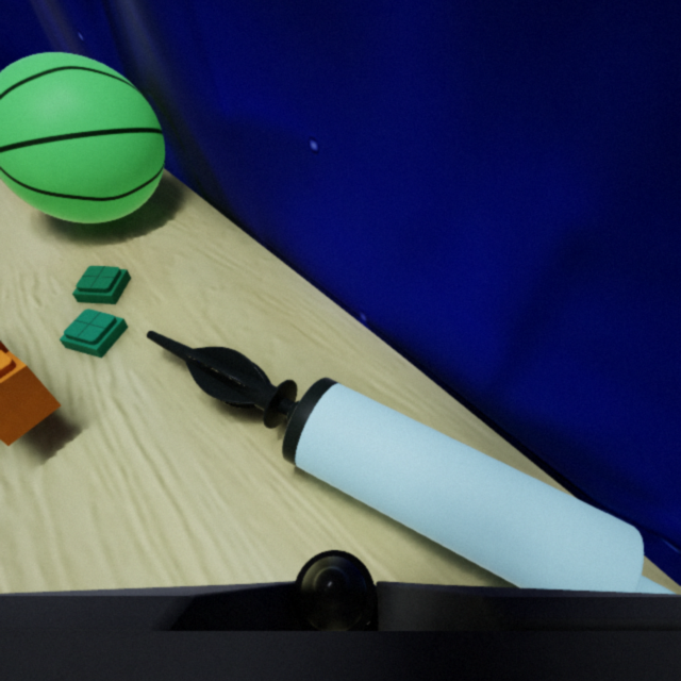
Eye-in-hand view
EE-frame delta to the green ball at pixel x=90, y=160	Left by 7.5 inches / up by 8.8 inches / forward by 8.7 inches.
the light blue hand pump at pixel x=550, y=541 left-right offset from the gripper axis	Right by 3.6 inches.
tool-frame planar fingertip move to the green square plate at pixel x=97, y=331	Left by 6.8 inches / up by 3.5 inches.
end effector to the light blue hand pump at pixel x=550, y=541 axial	3.7 inches.
gripper advance needed to reach the green square plate at pixel x=97, y=331	8.2 inches.
